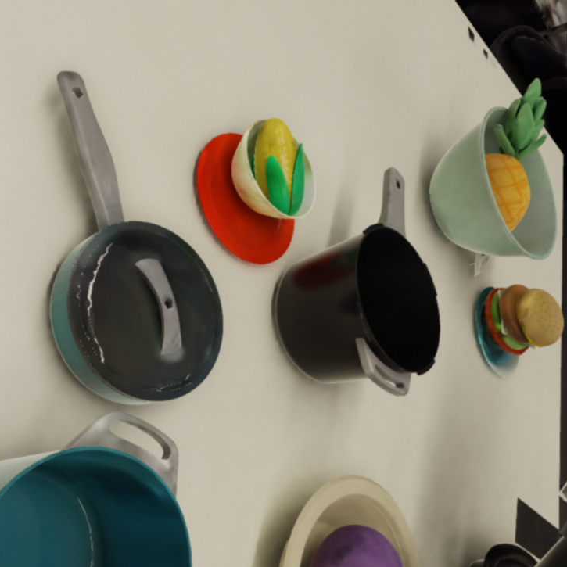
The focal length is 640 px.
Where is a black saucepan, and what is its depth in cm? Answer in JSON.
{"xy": [346, 331], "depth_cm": 45.4}
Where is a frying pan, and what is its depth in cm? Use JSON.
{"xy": [91, 131], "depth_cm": 39.2}
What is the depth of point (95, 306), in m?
0.358
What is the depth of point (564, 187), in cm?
200.8
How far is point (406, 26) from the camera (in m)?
0.768
